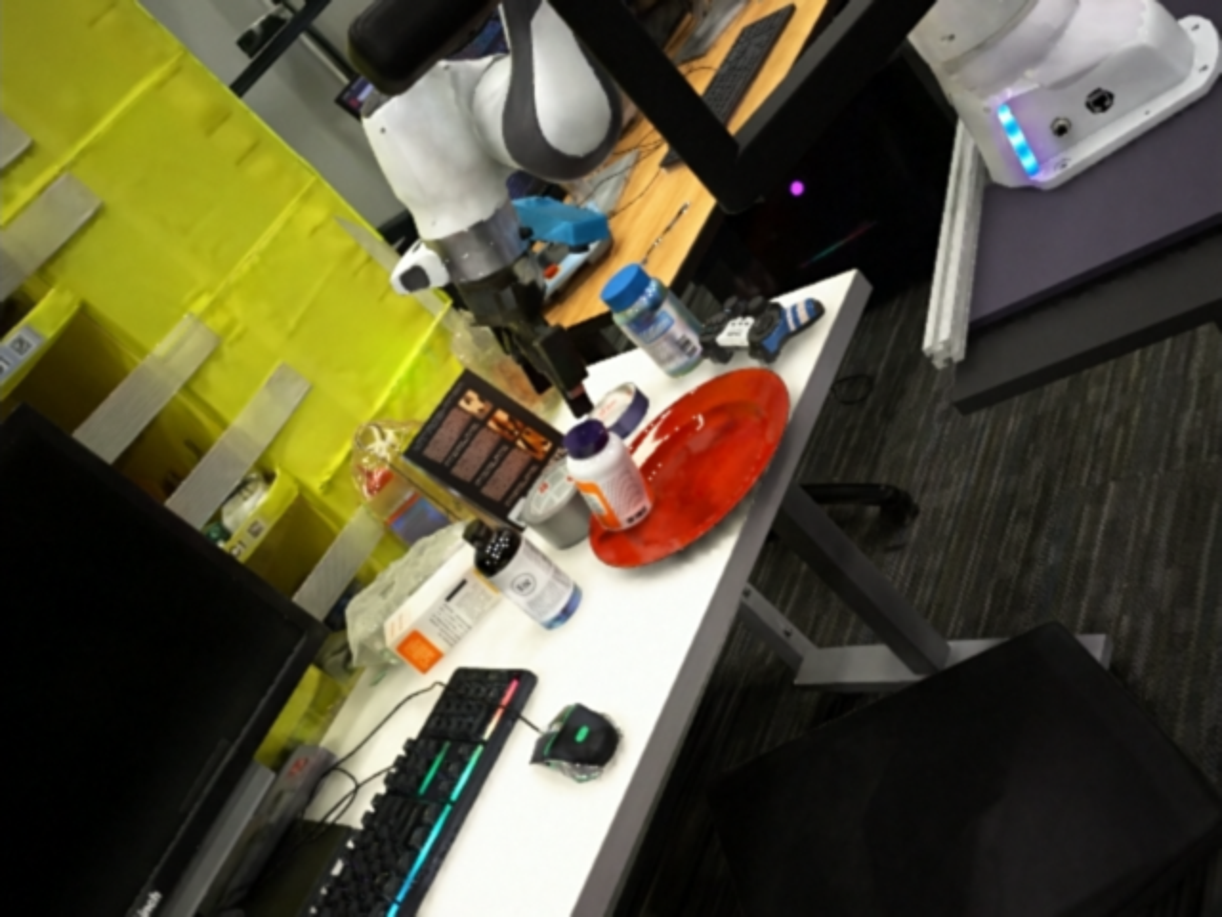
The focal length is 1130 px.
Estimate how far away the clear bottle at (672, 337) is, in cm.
137.4
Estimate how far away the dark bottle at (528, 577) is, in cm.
118.1
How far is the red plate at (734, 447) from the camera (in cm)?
113.4
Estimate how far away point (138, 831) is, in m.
1.06
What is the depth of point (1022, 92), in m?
0.98
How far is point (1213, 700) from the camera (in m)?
1.43
